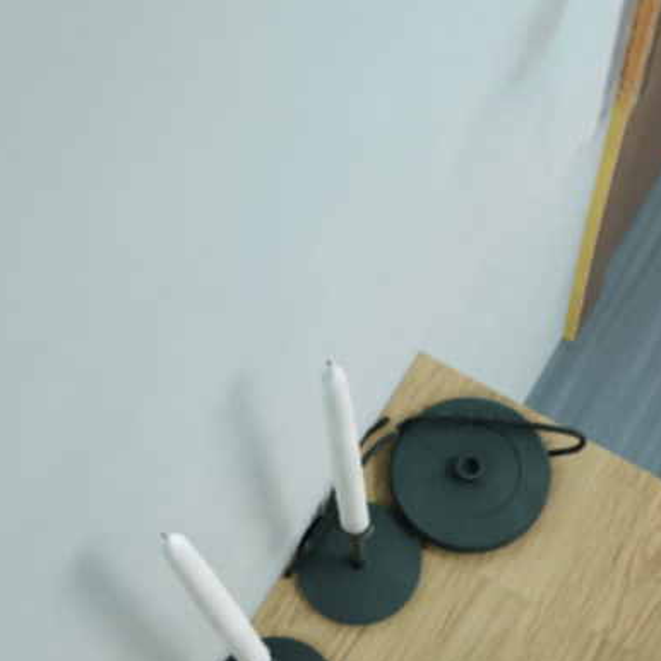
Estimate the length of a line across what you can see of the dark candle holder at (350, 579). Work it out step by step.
True size ≈ 11.0 cm
Edge pixels: (330, 619), (398, 514)
Size in pixels = √((398 − 330)² + (619 − 514)²) = 125 px
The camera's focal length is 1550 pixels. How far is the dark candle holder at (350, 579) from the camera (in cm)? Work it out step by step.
Distance from the camera = focal length × true size / size in pixels = 1550 × 11.0 / 125 = 136.4 cm
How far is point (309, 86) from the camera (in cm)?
84.0
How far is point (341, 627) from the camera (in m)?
1.345
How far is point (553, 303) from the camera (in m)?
2.092
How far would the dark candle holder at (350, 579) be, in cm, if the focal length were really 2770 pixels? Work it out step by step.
Distance from the camera = focal length × true size / size in pixels = 2770 × 11.0 / 125 = 243.8 cm
